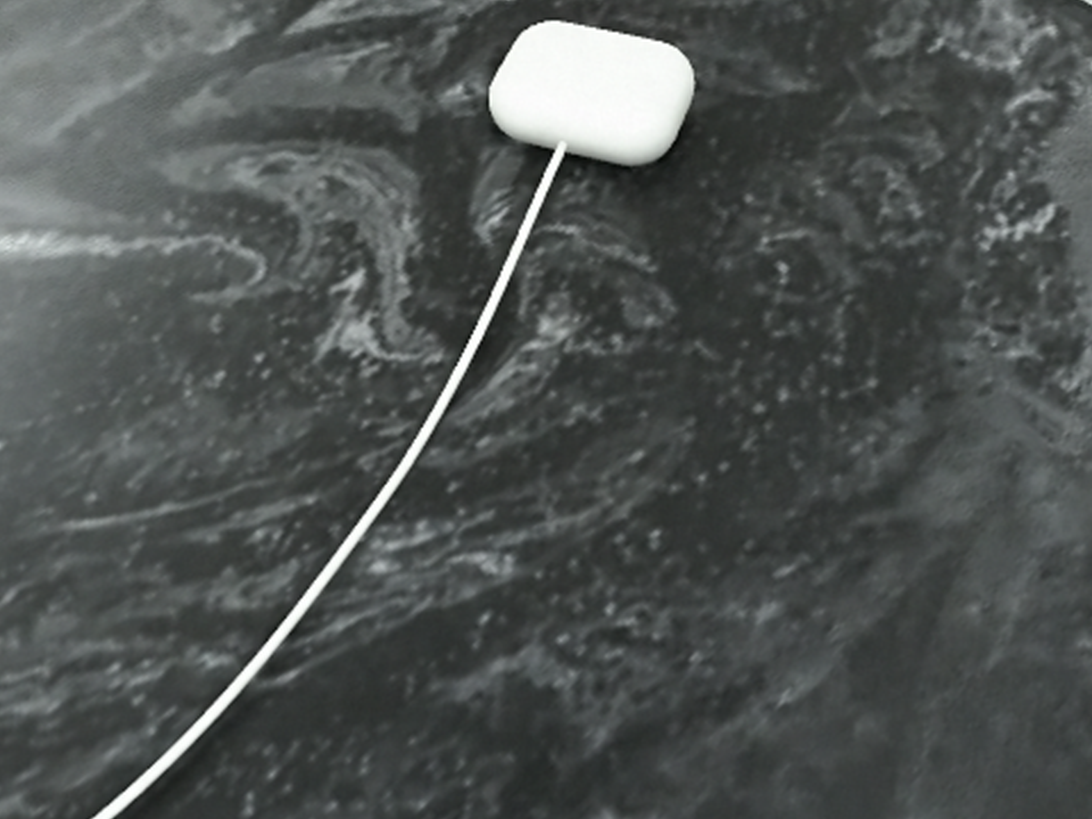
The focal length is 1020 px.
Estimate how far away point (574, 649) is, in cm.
23.1
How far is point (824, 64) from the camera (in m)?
0.34
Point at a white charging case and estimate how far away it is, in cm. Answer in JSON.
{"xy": [635, 108], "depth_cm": 29.9}
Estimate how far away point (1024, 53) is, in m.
0.34
